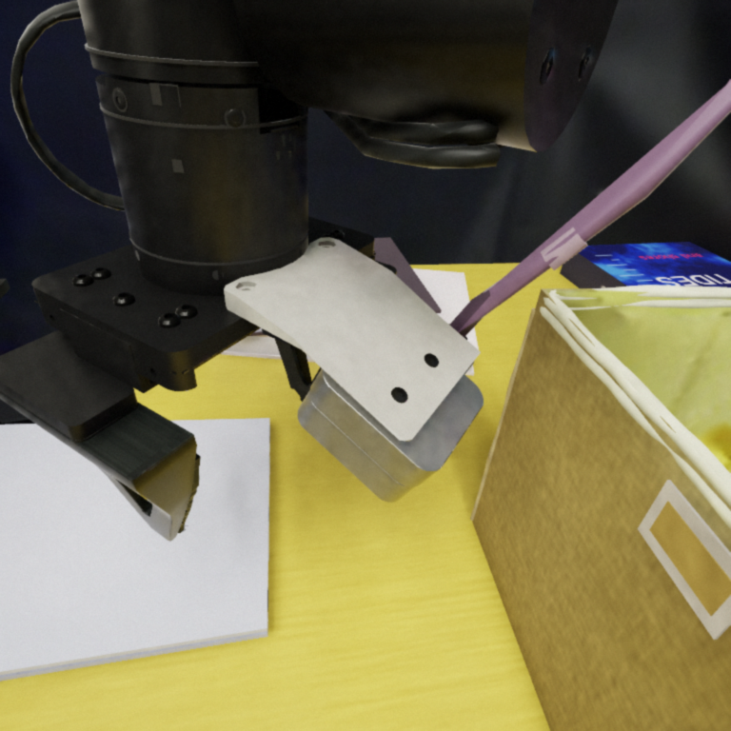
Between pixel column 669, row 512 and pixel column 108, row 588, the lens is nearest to pixel column 669, row 512.
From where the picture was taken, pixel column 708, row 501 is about 0.137 m away.
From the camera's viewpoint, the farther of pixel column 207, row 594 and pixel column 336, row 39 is pixel column 207, row 594.
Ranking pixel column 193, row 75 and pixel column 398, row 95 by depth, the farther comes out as pixel column 193, row 75.
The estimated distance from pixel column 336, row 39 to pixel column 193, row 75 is 0.046 m.
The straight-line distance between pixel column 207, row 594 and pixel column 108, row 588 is 0.053 m.
